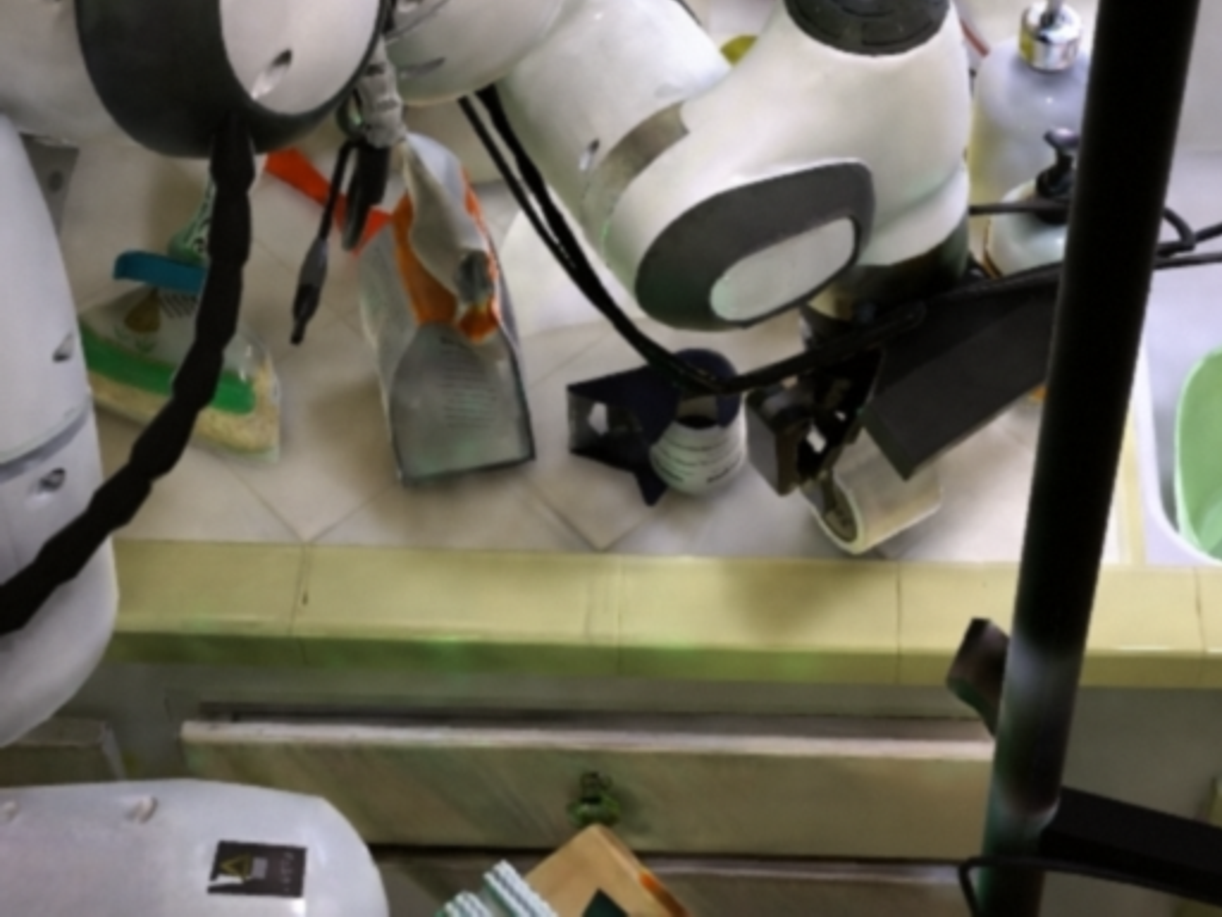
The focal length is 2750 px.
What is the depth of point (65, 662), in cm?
82.3
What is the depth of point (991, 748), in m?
1.487
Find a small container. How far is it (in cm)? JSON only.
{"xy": [662, 421], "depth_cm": 142.5}
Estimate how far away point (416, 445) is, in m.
1.440
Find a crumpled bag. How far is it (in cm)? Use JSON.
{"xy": [447, 304], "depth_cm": 138.5}
